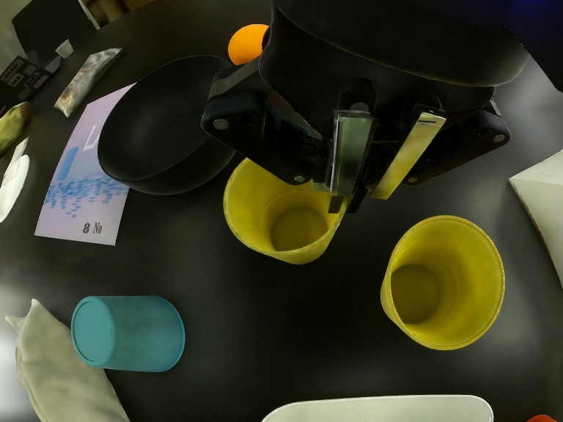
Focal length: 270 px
The snack bag at x=91, y=72 vs the blue cup at x=120, y=336, which is nearer the lens?
The blue cup.
For this image, determine the depth of the spot at pixel x=58, y=413.
12.8 centimetres.
The spot at pixel x=201, y=225 or the black bowl at x=181, y=183: which one is nearer the camera?
The black bowl at x=181, y=183.
Not the pixel distance, the real one: how far is the snack bag at x=91, y=72 from the blue cup at x=120, y=336?
58.6 centimetres.
Which of the spot at pixel x=29, y=206 and the spot at pixel x=86, y=16 is the camera farther from?
The spot at pixel x=86, y=16.
